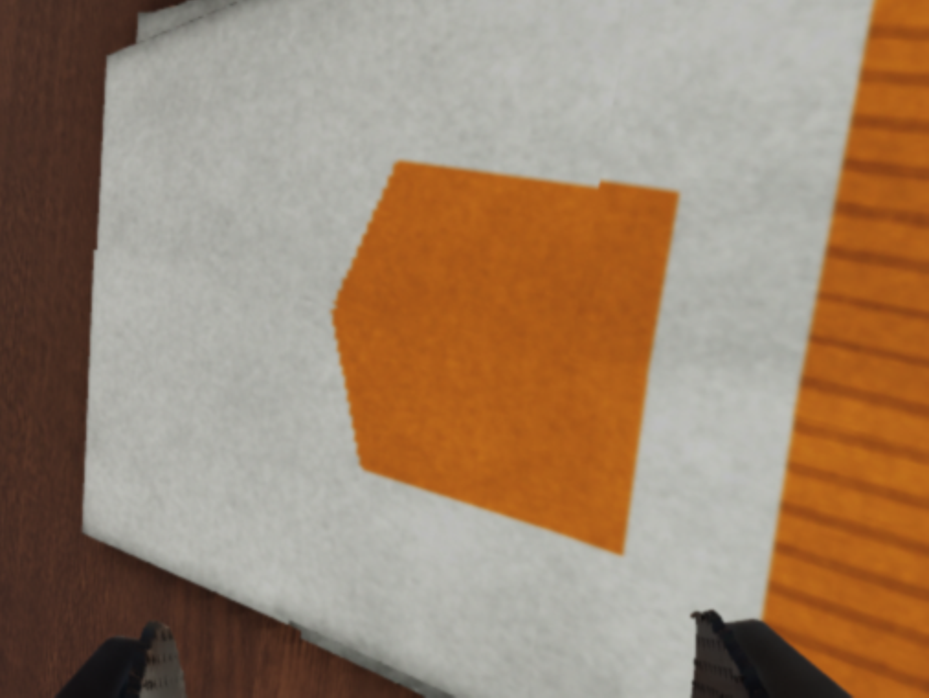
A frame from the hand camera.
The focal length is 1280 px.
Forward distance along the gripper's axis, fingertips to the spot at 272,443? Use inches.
6.9 inches.

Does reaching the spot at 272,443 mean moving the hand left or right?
Left.

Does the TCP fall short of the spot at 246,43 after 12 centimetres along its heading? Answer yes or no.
Yes.

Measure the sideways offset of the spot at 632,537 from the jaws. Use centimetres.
4.3 centimetres to the right.

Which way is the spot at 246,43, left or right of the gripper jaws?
Left.

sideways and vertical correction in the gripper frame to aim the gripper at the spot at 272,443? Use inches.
1.1 inches to the left; 4.0 inches down.

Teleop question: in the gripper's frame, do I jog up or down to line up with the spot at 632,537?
Down.

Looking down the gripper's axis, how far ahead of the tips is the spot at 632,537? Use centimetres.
11.3 centimetres.

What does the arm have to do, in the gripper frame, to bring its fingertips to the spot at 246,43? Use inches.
1.4 inches to the left; 0.8 inches down; 8.8 inches forward.

